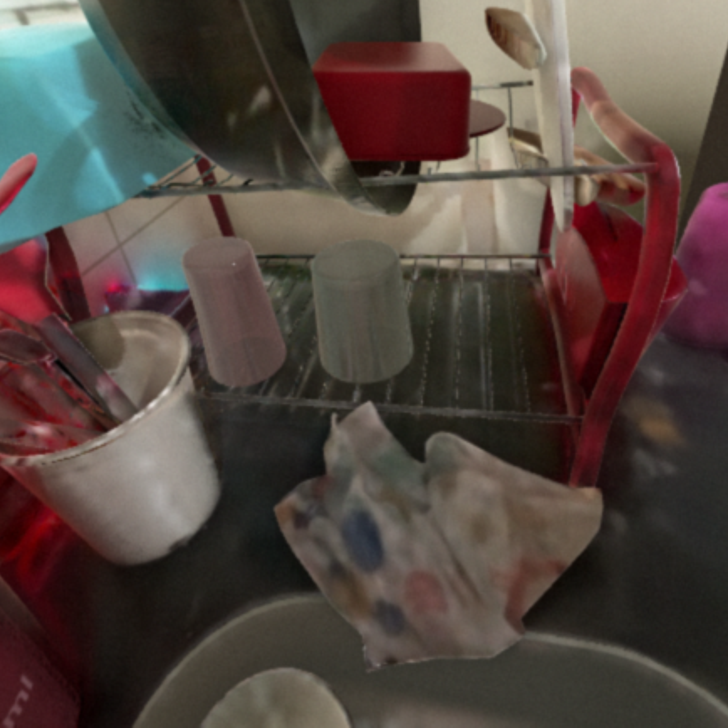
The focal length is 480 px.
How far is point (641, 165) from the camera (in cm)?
21.5
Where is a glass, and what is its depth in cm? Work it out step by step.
Location: (356, 327)
Endpoints: (354, 240), (369, 382)
Apparent size = √((369 - 354)² + (382 - 240)²) = 143 px
Actual size ≈ 10.6 cm
Depth = focal length · actual size / apparent size = 480 · 10.6 / 143 = 35.6 cm
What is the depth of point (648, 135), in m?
0.243
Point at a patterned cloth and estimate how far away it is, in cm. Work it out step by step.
Location: (423, 552)
Endpoints: (280, 503), (536, 600)
Apparent size = √((536 - 280)² + (600 - 503)²) = 274 px
Actual size ≈ 15.2 cm
Depth = focal length · actual size / apparent size = 480 · 15.2 / 274 = 26.6 cm
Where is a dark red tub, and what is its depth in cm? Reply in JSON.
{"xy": [390, 93], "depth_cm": 24.3}
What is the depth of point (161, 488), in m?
0.271
